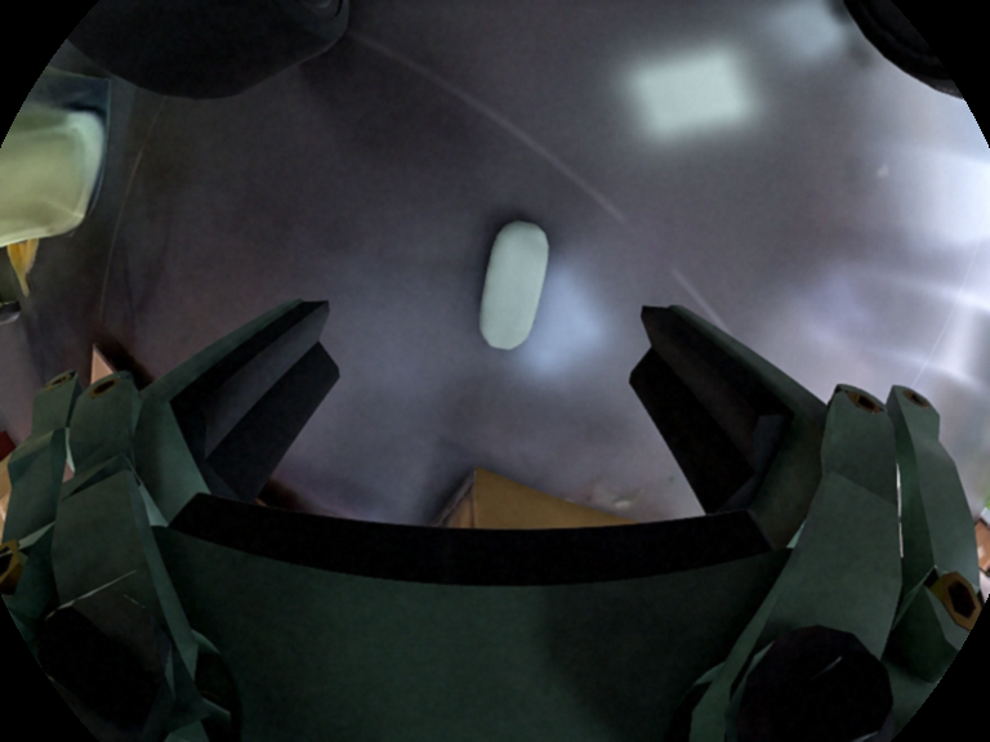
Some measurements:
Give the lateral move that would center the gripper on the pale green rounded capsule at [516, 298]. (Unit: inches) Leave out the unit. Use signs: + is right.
+0.5
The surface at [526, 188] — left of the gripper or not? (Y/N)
N.
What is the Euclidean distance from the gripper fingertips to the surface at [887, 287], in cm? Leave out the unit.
30.9
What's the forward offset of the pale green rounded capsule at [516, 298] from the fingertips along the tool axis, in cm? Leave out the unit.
5.8
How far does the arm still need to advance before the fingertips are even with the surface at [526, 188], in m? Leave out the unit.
0.072
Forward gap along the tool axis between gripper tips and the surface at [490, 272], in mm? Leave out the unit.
60
